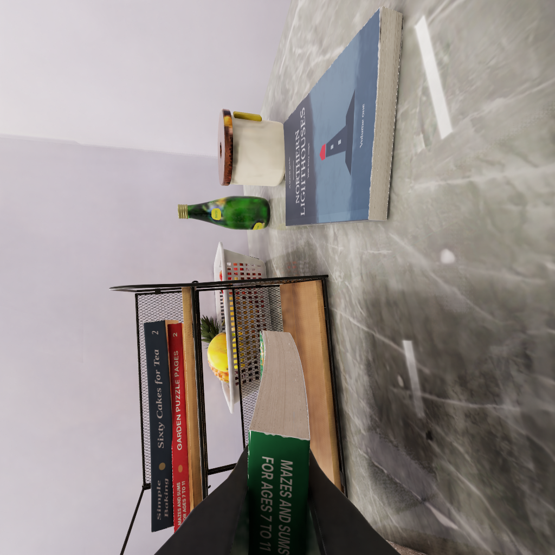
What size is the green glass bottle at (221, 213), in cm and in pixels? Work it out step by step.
Real span ≈ 16.3 cm
Edge pixels: (188, 213), (270, 213)
Span in pixels = 270 − 188 = 82 px
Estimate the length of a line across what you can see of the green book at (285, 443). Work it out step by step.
Real span ≈ 2.2 cm
Edge pixels: (248, 442), (309, 444)
Span in pixels = √((309 − 248)² + (444 − 442)²) = 61 px
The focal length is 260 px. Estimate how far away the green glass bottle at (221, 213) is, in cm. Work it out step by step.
Depth = focal length × real span ÷ span in pixels = 260 × 16.3 ÷ 82 = 51.7 cm
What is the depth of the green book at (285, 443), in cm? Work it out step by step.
Depth = focal length × real span ÷ span in pixels = 260 × 2.2 ÷ 61 = 9.4 cm
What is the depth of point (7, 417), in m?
0.57
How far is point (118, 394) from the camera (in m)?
0.64
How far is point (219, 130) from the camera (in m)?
0.43
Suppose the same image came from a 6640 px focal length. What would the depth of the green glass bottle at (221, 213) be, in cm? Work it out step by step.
Depth = focal length × real span ÷ span in pixels = 6640 × 16.3 ÷ 82 = 1319.9 cm
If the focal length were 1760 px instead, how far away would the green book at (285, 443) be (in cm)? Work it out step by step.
Depth = focal length × real span ÷ span in pixels = 1760 × 2.2 ÷ 61 = 63.5 cm
